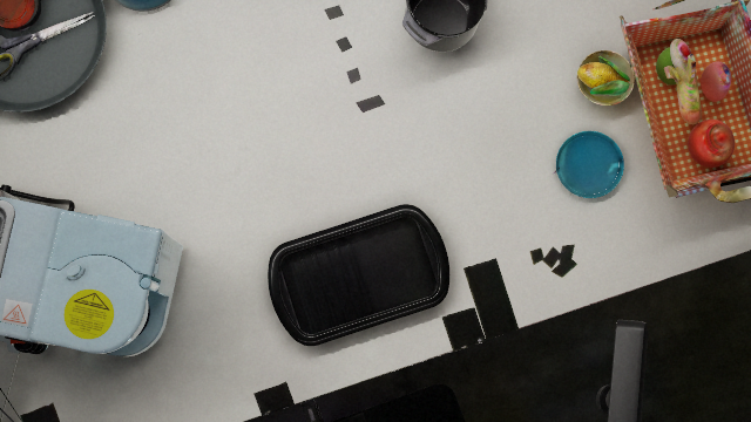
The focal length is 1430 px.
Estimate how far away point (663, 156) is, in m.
2.022
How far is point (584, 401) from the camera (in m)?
2.804
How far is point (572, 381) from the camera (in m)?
2.809
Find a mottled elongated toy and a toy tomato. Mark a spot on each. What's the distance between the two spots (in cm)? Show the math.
Mottled elongated toy: pixel (684, 63), depth ≈ 199.2 cm
Toy tomato: pixel (712, 147), depth ≈ 200.1 cm
Offset in the image plane ≈ 12.2 cm
Depth offset = 200.1 - 199.2 = 0.9 cm
Straight-line distance = √(offset in the image plane² + depth offset²) = √(12.2² + 0.9²) = 12.2 cm
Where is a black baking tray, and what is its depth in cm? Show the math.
Location: (325, 297)
Edge pixels: (272, 303), (444, 246)
Size in the image = √((444 - 272)² + (303 - 246)²) = 181 px
True size ≈ 25.8 cm
Distance from the camera = focal length × true size / size in the image = 1430 × 25.8 / 181 = 203.8 cm
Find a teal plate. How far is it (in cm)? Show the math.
Location: (582, 154)
Edge pixels: (556, 164), (623, 164)
Size in the image = 623 - 556 = 67 px
True size ≈ 9.8 cm
Distance from the camera = focal length × true size / size in the image = 1430 × 9.8 / 67 = 209.2 cm
